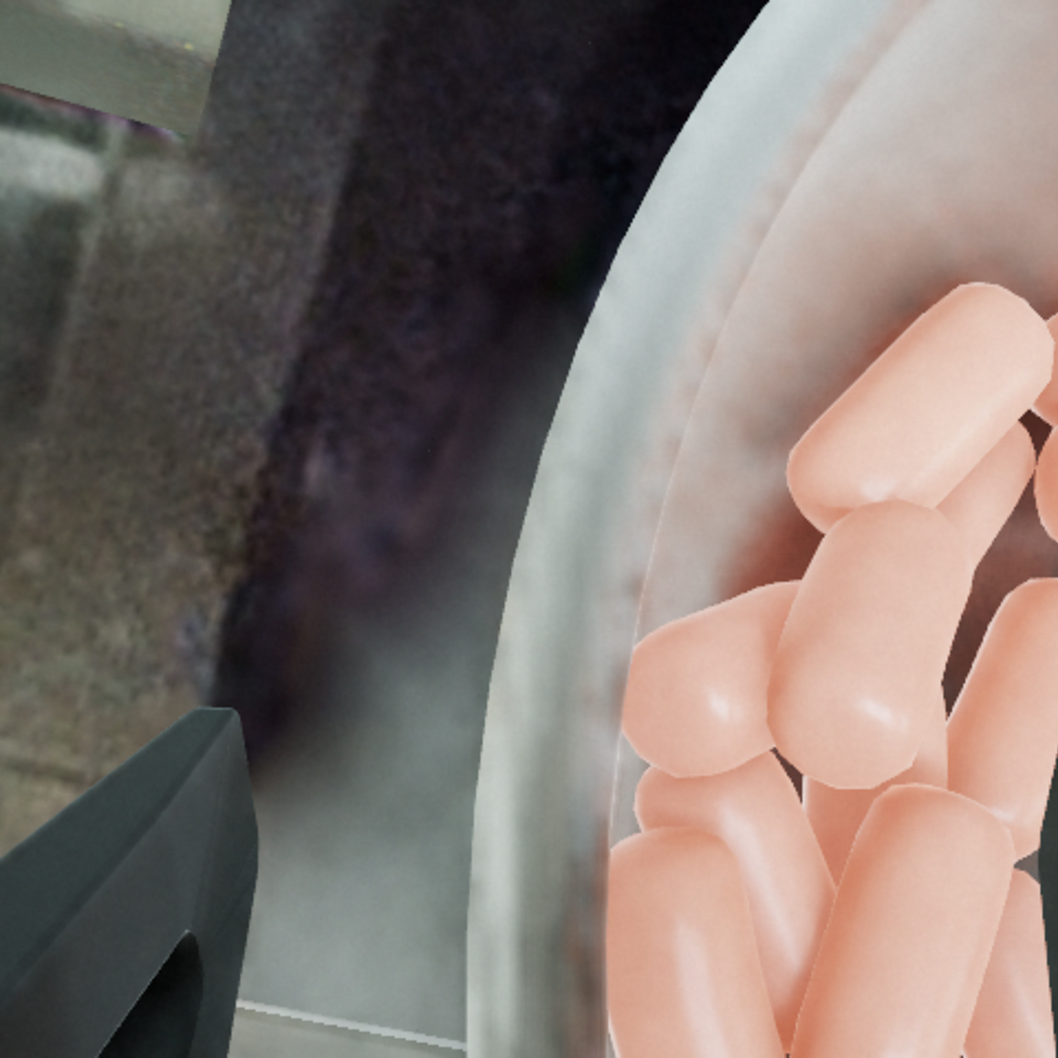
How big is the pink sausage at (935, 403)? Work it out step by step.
Actual size ~ 4.0 cm
Opposite edges: (813, 526), (1031, 308)
Size in pixels = sqrt((1031 - 813)**2 + (526 - 308)**2) = 308 px
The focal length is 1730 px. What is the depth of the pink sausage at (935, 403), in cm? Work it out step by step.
Distance from the camera = focal length * actual size / size in pixels = 1730 * 4.0 / 308 = 22.5 cm
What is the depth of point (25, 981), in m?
0.08
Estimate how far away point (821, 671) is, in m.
0.19
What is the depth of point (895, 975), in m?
0.20
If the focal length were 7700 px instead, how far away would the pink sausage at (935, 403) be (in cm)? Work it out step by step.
Distance from the camera = focal length * actual size / size in pixels = 7700 * 4.0 / 308 = 100.0 cm
